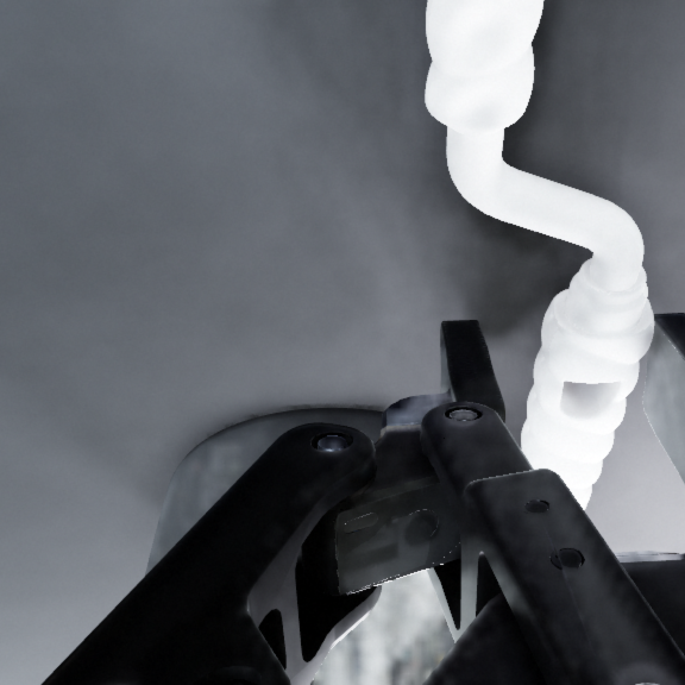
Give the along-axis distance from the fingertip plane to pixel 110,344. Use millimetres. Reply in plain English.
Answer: Pixel 110,344 lies ahead of the gripper tips, along the gripper axis, by 20 millimetres.
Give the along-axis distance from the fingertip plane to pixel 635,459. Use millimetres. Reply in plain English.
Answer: Pixel 635,459 lies ahead of the gripper tips, along the gripper axis, by 37 millimetres.
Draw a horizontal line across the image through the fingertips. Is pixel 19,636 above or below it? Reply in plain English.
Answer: In the image, pixel 19,636 is below the fingertips.
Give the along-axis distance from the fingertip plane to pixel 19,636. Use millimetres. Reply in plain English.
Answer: Pixel 19,636 lies ahead of the gripper tips, along the gripper axis, by 87 millimetres.
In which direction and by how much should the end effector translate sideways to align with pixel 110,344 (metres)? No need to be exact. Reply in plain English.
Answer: The lateral move that lines the hand up with pixel 110,344 is 0.09 metres to the left.
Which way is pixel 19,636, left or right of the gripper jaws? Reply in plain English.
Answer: Relative to my fingers, pixel 19,636 is on my left.
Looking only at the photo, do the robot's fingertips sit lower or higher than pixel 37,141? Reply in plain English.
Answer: The robot's fingertips are lower in the photo.
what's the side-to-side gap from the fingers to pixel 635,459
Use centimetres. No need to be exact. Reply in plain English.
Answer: The sideways correction needed to align the end effector with pixel 635,459 is 3 centimetres to the right.
